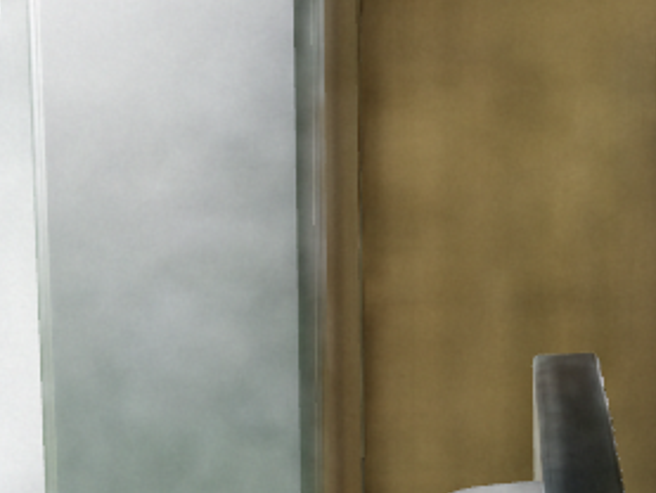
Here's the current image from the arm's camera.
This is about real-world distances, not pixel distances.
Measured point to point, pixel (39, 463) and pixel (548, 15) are 0.20 m apart.
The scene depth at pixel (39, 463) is 0.38 m.
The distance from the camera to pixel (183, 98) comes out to 0.20 m.
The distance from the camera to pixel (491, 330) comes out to 0.23 m.
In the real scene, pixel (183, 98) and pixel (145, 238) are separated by 0.02 m, point to point.
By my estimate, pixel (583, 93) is 0.22 m from the camera.
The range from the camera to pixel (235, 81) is 0.20 m.
